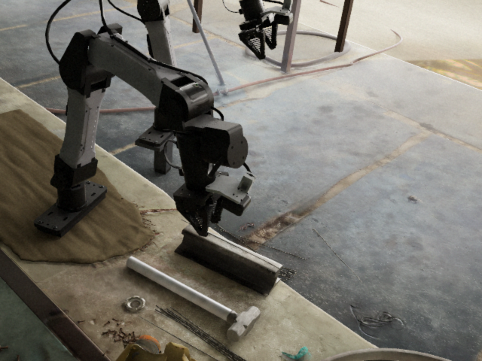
A grasp on the grey metal bar near (255, 271) requires a jaw opening of about 7.5 centimeters.
Measured along its longest side, the grey metal bar near (255, 271) is about 24.0 centimeters.
Along the camera's viewing axis, the silver ring near (130, 299) is 111.3 centimeters out.
